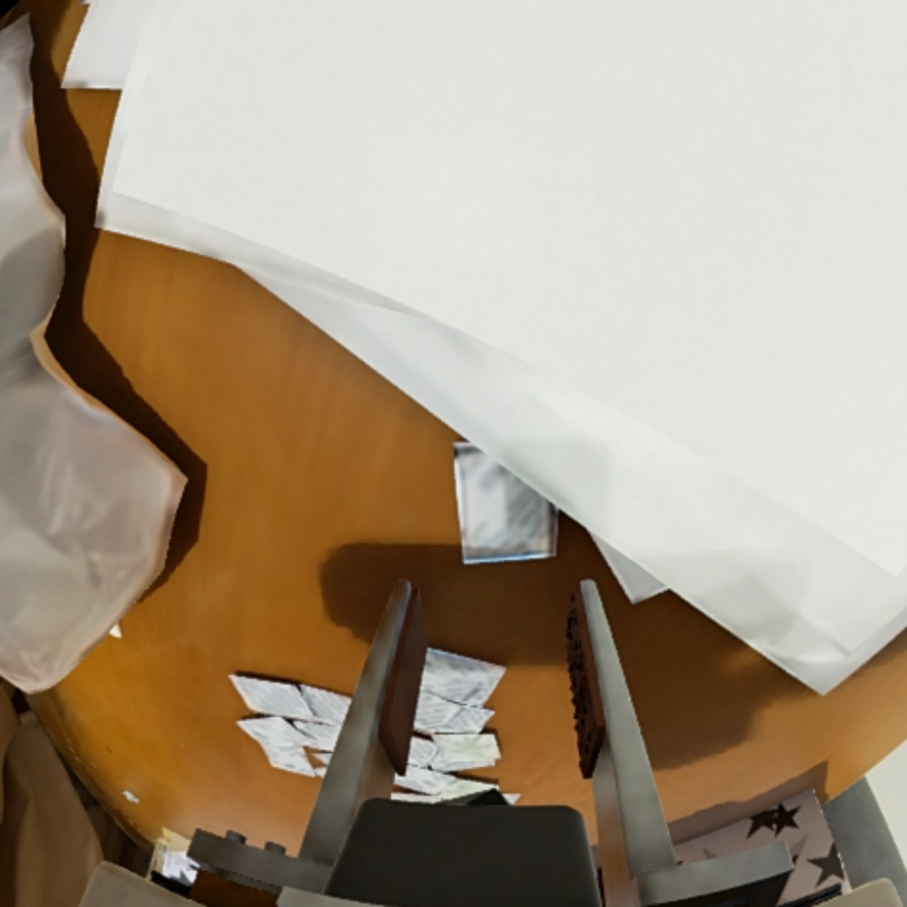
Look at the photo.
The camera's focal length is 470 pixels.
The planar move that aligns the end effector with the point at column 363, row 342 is 3.1 cm to the left and 7.8 cm up.
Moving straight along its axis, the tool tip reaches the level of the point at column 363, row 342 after 1.0 cm.
